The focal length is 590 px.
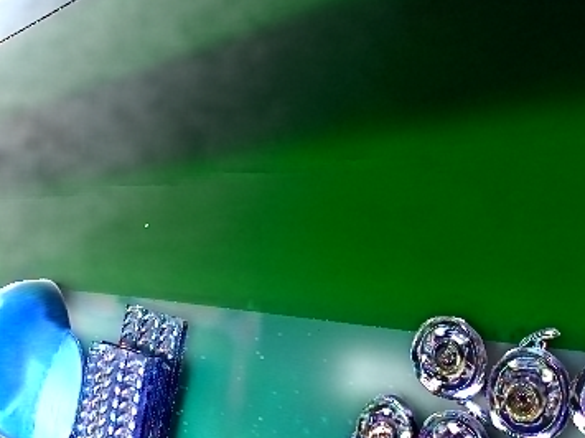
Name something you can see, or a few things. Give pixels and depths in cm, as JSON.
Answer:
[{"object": "light blue cap", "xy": [35, 353], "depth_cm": 71.7}]

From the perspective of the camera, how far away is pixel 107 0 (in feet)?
2.76

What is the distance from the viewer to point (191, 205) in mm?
607

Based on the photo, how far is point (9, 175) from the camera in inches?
39.04

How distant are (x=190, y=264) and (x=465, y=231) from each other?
0.31m

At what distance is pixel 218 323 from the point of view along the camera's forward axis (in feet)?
1.78

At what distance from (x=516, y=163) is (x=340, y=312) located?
0.556 feet

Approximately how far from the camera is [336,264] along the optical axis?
447 millimetres

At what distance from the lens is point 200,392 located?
542 millimetres

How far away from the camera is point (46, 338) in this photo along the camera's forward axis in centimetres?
72.4

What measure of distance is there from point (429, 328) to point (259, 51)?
0.33 metres

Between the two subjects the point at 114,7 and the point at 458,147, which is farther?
the point at 114,7

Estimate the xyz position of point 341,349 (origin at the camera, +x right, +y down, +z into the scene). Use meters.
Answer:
(0.038, 0.097, 0.428)

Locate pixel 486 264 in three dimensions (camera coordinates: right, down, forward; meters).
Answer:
(0.122, 0.029, 0.352)

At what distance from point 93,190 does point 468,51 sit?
1.733 ft

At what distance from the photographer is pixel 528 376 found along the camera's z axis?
12.24 inches
